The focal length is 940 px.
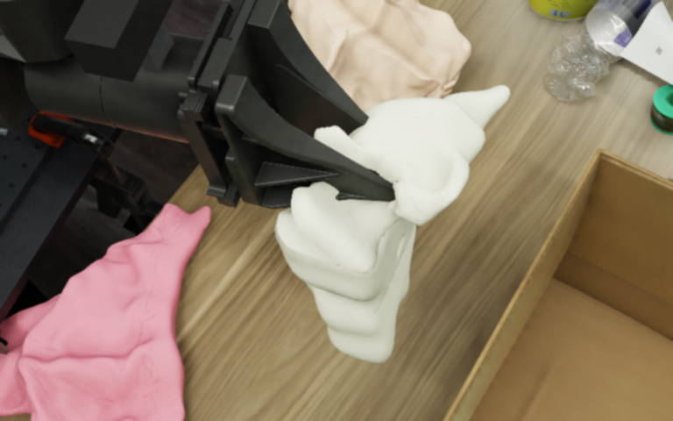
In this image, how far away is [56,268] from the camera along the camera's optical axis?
175.9cm

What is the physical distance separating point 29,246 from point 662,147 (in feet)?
2.243

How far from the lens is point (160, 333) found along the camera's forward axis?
92.3cm

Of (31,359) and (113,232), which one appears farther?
(113,232)

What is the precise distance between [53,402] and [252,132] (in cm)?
54.1

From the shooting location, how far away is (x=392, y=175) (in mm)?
509

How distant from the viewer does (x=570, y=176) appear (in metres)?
1.023

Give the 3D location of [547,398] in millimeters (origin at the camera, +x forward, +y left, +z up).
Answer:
(914, -205, -182)

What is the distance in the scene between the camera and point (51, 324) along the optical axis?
3.056ft

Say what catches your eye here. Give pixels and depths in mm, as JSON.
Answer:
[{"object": "white cloth", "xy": [340, 246], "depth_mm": 513}]

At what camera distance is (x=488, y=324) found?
954 millimetres

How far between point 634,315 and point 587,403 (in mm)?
100

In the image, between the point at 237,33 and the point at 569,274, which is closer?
the point at 237,33

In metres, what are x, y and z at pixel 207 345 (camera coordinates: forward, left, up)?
(0.959, 0.132, -0.137)

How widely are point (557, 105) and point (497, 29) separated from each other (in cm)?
12.4

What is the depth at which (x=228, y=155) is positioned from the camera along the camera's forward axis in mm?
490

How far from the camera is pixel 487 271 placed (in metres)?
0.979

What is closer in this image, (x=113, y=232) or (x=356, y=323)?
(x=356, y=323)
